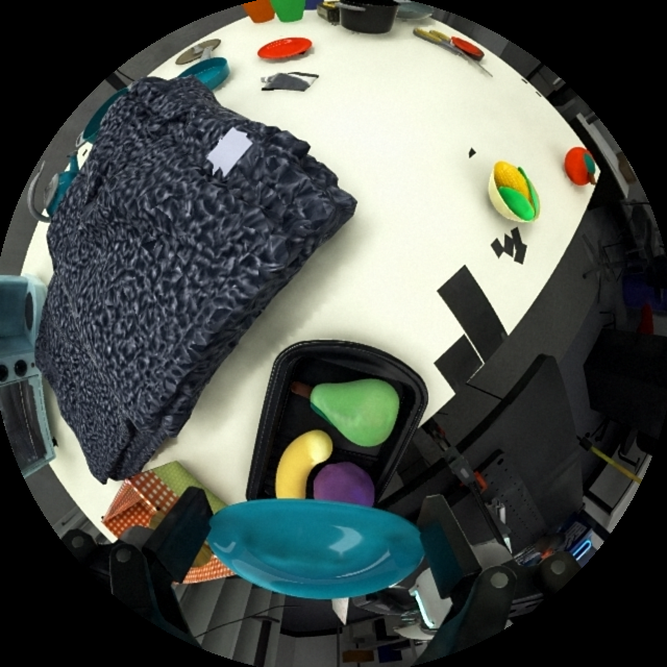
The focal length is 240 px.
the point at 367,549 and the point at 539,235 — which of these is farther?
the point at 539,235

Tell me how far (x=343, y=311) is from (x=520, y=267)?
238mm

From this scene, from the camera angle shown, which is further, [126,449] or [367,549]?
[126,449]

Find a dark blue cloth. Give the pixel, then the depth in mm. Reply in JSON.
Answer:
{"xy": [170, 208], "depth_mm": 134}

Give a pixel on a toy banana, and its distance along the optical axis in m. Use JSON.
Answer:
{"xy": [310, 446], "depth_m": 0.197}

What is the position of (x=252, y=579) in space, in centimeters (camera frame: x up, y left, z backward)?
(-13.1, 4.3, -7.0)

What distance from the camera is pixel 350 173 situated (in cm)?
21.7

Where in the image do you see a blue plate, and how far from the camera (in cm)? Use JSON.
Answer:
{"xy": [301, 560], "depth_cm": 7.4}

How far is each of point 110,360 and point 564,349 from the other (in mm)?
1963

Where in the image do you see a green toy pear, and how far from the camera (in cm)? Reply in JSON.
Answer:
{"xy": [378, 403], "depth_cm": 18.1}

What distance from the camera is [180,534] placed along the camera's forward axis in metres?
0.046

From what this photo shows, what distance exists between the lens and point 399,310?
0.232 m

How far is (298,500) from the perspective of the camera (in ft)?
0.201

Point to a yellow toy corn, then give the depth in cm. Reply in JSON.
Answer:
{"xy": [509, 180], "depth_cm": 16.9}

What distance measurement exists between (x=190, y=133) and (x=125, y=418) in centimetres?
32.2

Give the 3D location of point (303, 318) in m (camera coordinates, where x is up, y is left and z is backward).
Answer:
(0.015, 0.030, -0.233)

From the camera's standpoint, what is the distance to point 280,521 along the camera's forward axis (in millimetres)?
70

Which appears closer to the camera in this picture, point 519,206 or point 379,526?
point 379,526

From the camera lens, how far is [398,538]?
0.069 metres

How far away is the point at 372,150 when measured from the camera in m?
0.214

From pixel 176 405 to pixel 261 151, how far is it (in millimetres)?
223

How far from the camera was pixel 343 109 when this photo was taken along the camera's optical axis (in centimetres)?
20.6
